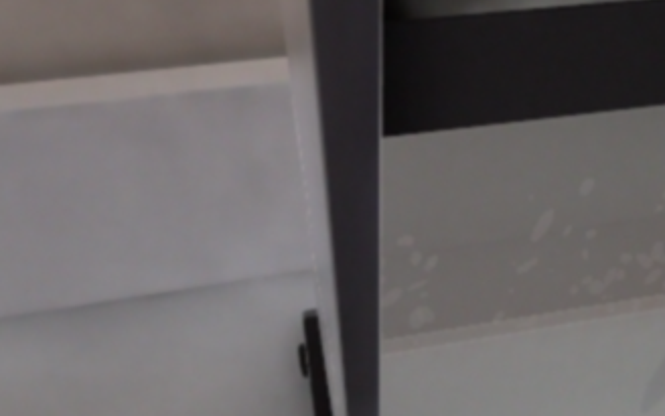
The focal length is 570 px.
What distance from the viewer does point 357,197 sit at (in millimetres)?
45

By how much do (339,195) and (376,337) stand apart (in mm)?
21

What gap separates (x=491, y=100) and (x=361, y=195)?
0.61 inches

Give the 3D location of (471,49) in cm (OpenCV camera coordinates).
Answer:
(1.2, -1.3, 4.7)

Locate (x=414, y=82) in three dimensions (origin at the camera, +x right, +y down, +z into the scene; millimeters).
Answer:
(7, -11, 48)

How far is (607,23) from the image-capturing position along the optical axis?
0.05m

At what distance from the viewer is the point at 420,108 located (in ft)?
0.16

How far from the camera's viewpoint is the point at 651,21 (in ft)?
0.15

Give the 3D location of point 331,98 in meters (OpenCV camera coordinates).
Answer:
(0.000, -0.007, 0.039)

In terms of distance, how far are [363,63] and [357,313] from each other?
27 mm

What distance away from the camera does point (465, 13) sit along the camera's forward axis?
4.5cm

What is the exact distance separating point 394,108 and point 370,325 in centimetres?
2.2

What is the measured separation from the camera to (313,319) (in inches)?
7.90

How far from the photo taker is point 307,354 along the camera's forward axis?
19.1cm

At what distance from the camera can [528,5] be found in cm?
4.5

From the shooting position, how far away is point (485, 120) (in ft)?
0.17
